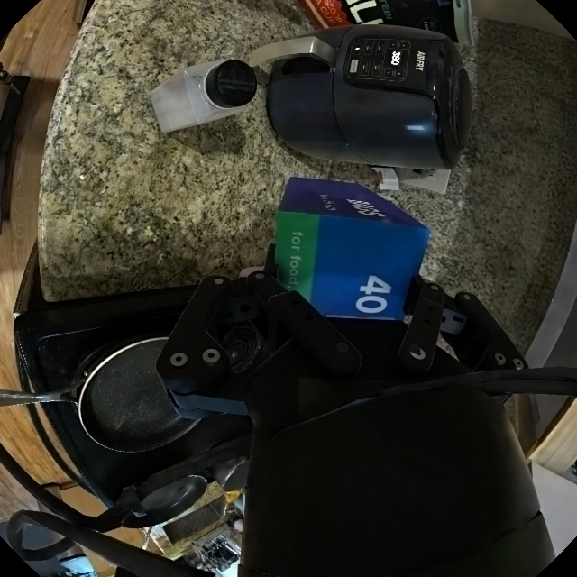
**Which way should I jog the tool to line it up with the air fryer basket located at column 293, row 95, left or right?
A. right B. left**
B

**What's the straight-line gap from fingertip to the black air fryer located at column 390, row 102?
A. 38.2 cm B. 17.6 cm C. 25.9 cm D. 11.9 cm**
C

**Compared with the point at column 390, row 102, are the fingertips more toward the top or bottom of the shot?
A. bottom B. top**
A

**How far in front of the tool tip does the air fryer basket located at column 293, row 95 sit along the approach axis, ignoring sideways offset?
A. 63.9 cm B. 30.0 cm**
B

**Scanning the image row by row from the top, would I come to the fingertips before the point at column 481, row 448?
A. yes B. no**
A

